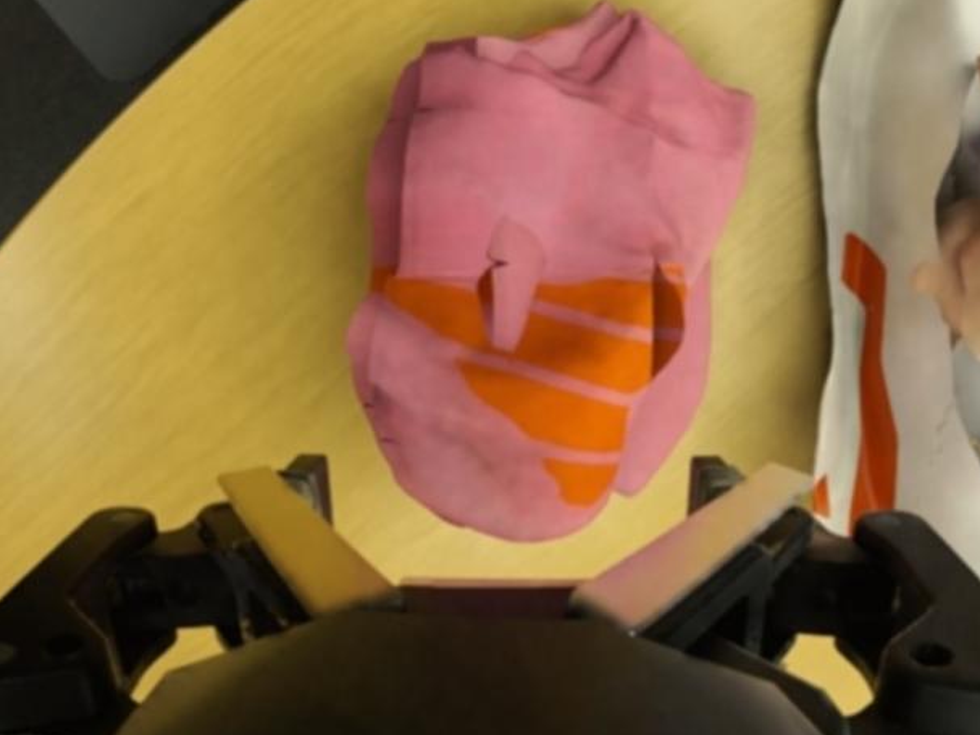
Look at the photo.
1. sideways and vertical correction to aim the gripper at the pink cloth at (573, 215) in meters? Just the number. Positive means right and up.
0.018, 0.066
2. Okay so which is closer to the fingers, the point at (490, 162) or the point at (91, 260)?
point at (490, 162)
3. distance from camera to the pink cloth at (573, 215) in meters? Just the number.
0.211
4. Along the approach direction, how far is the point at (817, 638) past the fingertips in meters? Just the number.
0.263
